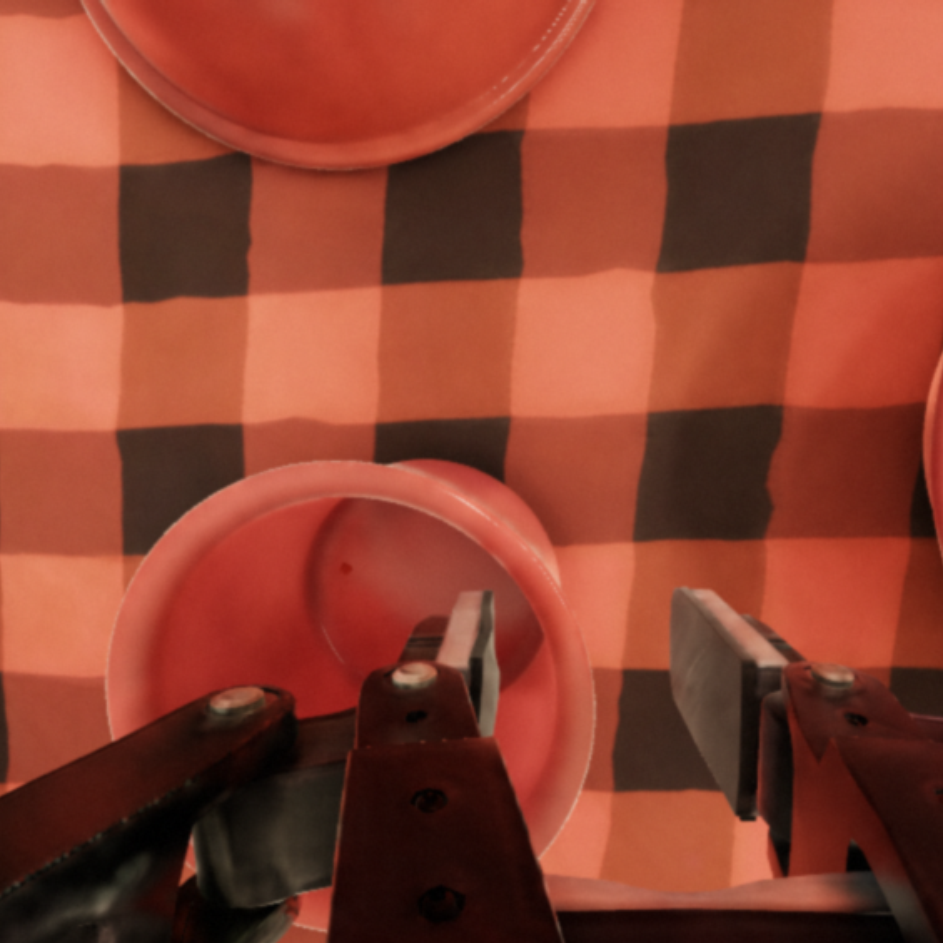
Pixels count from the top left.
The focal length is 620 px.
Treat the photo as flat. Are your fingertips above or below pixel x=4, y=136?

below

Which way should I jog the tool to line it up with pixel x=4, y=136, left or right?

left

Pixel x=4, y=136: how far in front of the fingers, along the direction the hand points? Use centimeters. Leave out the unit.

8.1

